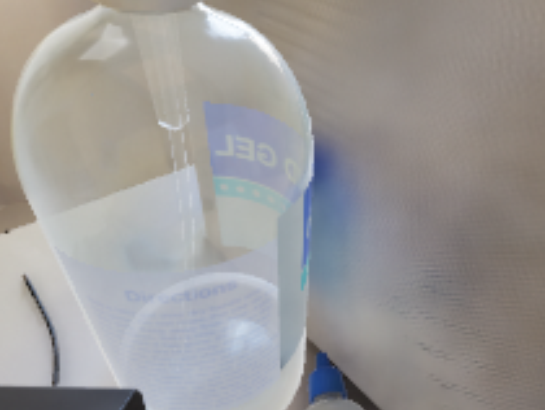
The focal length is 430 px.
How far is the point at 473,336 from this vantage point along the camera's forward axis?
0.144 m

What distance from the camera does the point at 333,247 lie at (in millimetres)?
197

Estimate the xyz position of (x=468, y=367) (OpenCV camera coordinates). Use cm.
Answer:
(7.8, 6.2, 15.3)

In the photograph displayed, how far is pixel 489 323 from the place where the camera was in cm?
13.6

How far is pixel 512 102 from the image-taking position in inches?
3.95

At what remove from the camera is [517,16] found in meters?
0.092

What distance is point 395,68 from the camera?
127mm

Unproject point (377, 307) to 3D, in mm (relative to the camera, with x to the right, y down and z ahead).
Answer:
(52, 46, 187)

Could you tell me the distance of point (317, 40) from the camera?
0.151m

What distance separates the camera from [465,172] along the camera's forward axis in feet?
0.394
